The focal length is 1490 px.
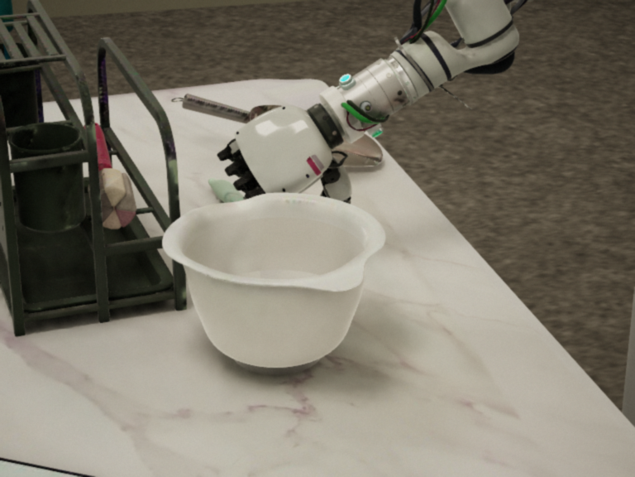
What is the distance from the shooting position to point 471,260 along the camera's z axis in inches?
66.57

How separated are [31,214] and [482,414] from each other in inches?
19.37

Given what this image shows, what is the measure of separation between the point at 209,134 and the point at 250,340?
0.690m

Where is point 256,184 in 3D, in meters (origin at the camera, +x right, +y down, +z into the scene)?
(-0.065, -0.058, 1.603)

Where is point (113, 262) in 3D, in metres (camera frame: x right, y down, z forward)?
(-0.227, 0.026, 1.661)

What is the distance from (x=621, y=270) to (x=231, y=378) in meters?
1.958

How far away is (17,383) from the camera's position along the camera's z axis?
1.445 metres

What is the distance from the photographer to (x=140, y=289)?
5.162 ft

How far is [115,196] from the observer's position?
1.554 m

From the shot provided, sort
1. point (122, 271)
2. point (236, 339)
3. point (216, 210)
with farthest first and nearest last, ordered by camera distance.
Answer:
1. point (122, 271)
2. point (216, 210)
3. point (236, 339)

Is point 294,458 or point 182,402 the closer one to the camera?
point 294,458

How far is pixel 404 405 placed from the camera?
1408 mm

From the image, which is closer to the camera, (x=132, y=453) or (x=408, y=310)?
(x=132, y=453)

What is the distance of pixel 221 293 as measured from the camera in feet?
4.561

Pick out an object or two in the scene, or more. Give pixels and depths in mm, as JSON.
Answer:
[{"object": "silver metal utensil", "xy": [208, 104], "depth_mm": 1963}, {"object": "white mixing bowl", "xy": [295, 273], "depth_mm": 1544}, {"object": "dark green dish rack", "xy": [121, 273], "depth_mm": 1635}]

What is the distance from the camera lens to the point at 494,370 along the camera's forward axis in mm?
1467

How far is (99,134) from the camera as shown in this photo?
1753 mm

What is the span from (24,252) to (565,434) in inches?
26.09
